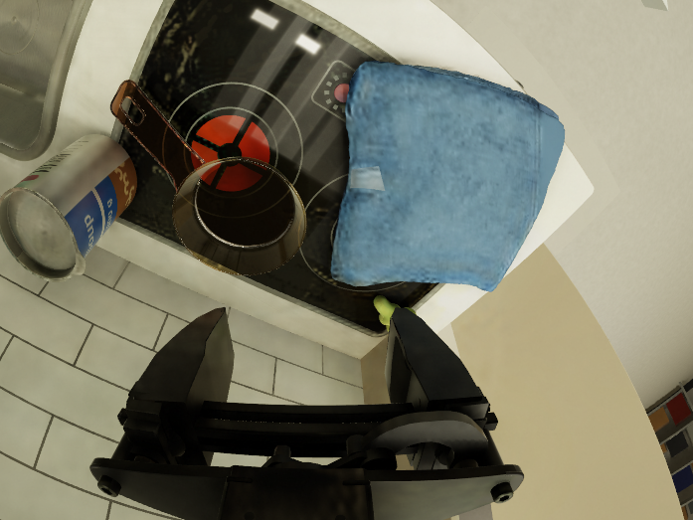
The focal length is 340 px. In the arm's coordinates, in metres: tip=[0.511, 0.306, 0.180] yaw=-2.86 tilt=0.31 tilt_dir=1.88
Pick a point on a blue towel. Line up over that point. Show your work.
Blue towel: at (413, 127)
Spot straight below the gripper: (312, 181)
Gap right in the picture ≈ 0.058 m
Gap up in the picture ≈ 0.042 m
Picture right, in the arm's axes = (cos(yaw), sin(yaw)) = (cos(-2.86), sin(-2.86)) = (-0.961, -0.278)
Picture up, in the arm's axes = (-sin(yaw), cos(yaw)) = (0.278, -0.961)
Move = gap right × picture right + gap up × picture up = 0.058 × (-0.961, -0.278) + 0.042 × (0.278, -0.961) = (-0.044, -0.056) m
New position = tip + move = (0.511, 0.306) + (-0.044, -0.056) = (0.467, 0.250) m
Distance to move = √((-0.044)² + (-0.056)²) = 0.071 m
Lined up already (within 0.02 m)? 0.071 ≥ 0.02, so no
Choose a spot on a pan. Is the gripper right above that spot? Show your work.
Pan: at (222, 231)
Spot straight below the gripper: (312, 181)
Gap right in the picture ≈ -0.065 m
Gap up in the picture ≈ -0.035 m
Picture right, in the arm's axes = (cos(yaw), sin(yaw)) = (cos(-2.86), sin(-2.86)) = (-0.961, -0.278)
Picture up, in the arm's axes = (-sin(yaw), cos(yaw)) = (0.278, -0.961)
Move = gap right × picture right + gap up × picture up = -0.065 × (-0.961, -0.278) + (-0.035) × (0.278, -0.961) = (0.053, 0.052) m
New position = tip + move = (0.511, 0.306) + (0.053, 0.052) = (0.564, 0.358) m
Distance to move = √(0.053² + 0.052²) = 0.074 m
Lined up (within 0.02 m)? 0.074 ≥ 0.02, so no
